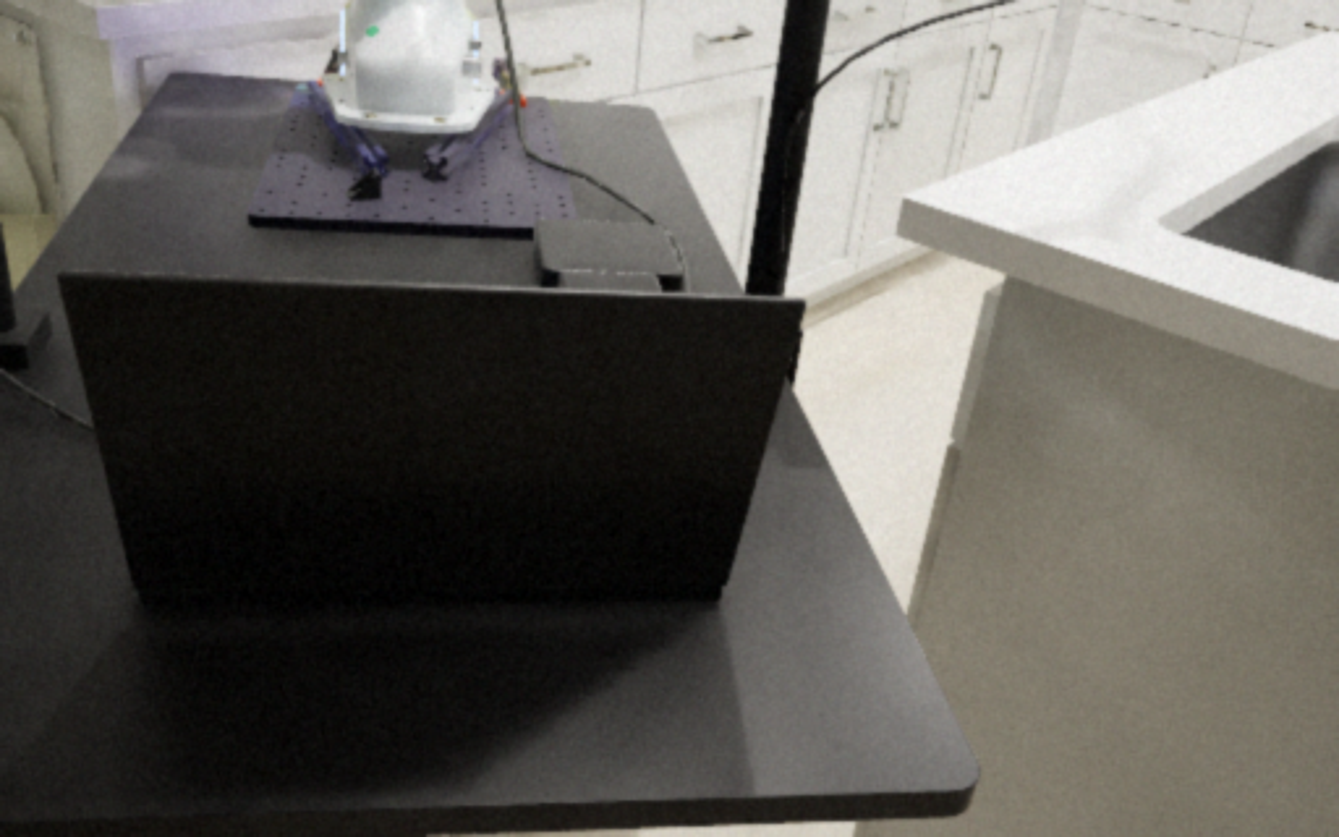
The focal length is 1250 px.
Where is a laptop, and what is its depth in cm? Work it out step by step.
Position in the image: (359, 506)
Edge pixels: (97, 437), (760, 462)
Size in the image = √((760 - 97)² + (462 - 437)²) = 663 px
Physical size ≈ 31.7 cm
Depth = focal length × physical size / size in the image = 1250 × 31.7 / 663 = 59.8 cm
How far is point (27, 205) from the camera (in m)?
1.716
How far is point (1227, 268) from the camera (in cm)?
104.0
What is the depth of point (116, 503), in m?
0.609
